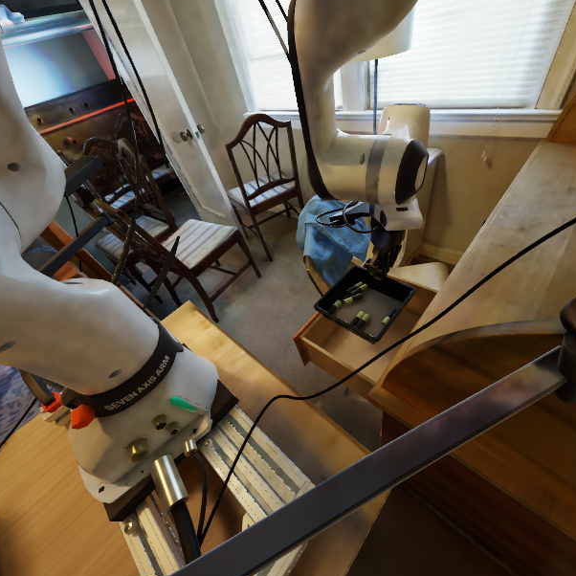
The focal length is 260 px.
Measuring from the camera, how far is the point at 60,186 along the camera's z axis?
0.946 feet

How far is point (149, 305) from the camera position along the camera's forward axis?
6.941 ft

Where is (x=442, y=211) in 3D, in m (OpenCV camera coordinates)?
(0.935, -0.445, 1.465)

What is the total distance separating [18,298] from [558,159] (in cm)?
139.2

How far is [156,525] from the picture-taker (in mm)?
326

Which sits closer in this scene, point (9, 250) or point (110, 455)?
point (9, 250)

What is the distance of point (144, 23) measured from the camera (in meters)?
1.411

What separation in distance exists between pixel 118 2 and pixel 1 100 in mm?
1956

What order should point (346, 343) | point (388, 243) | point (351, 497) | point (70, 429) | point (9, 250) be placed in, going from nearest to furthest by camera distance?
point (351, 497), point (9, 250), point (70, 429), point (388, 243), point (346, 343)

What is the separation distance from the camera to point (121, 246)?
6.124 feet

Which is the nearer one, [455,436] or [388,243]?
[455,436]

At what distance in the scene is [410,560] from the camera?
75.2 centimetres

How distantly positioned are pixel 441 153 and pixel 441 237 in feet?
1.632

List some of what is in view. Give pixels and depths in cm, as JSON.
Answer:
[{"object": "dining chair", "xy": [213, 242], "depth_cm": 163.5}, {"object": "black tray", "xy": [382, 301], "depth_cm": 60.9}]

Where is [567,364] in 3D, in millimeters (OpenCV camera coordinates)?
(175, 48, 138)

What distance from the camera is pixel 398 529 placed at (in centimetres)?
81.3

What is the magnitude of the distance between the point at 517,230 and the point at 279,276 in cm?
147.0

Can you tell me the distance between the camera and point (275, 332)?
1.595 meters
